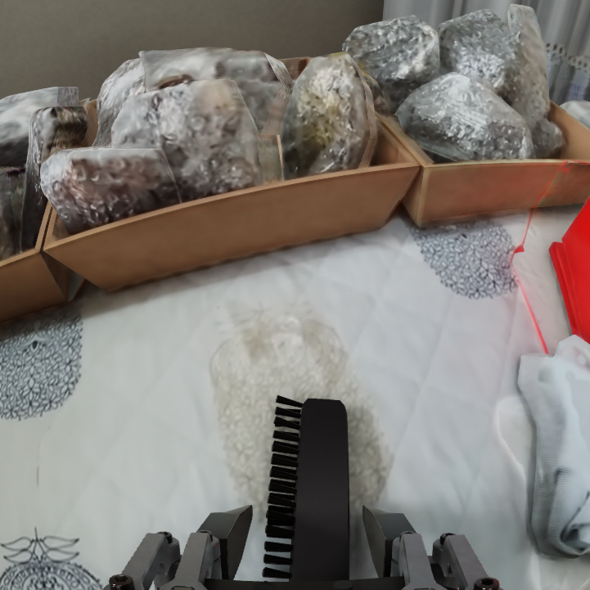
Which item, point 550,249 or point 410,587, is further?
point 550,249

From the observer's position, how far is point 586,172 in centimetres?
26.9

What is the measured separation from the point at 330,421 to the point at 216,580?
113mm

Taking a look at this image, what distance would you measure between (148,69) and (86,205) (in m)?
0.086

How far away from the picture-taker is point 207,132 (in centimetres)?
20.1

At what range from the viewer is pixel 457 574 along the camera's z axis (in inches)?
2.83

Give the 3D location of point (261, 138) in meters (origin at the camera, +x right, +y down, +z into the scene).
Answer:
(-0.021, -0.096, 0.229)

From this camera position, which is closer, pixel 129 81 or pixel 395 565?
pixel 395 565

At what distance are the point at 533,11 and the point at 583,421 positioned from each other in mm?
382

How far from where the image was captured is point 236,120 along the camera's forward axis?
0.205m

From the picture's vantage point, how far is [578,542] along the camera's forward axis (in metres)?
0.133

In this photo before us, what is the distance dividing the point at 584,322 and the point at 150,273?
30.4cm

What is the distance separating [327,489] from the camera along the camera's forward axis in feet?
0.530

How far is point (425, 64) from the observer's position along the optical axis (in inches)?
12.40

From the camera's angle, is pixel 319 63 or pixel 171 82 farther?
pixel 319 63

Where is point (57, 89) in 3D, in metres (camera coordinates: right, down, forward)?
(-0.228, -0.202, 0.296)

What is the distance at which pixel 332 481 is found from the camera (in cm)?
16.4
